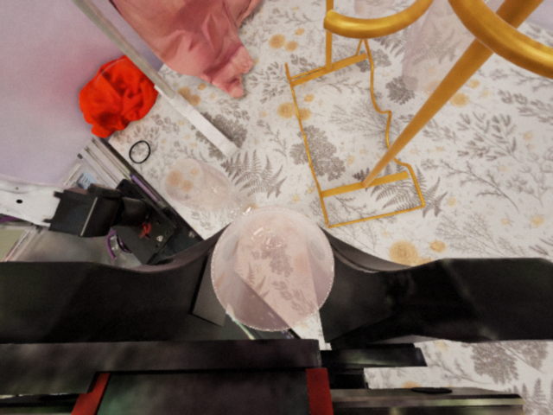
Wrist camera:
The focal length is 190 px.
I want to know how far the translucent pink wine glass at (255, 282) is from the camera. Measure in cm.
12.6 centimeters
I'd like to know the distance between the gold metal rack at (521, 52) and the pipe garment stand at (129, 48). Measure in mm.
475 millimeters
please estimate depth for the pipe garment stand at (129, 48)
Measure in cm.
32.1 centimeters
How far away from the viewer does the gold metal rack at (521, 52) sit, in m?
0.042 meters
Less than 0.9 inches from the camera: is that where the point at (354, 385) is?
no
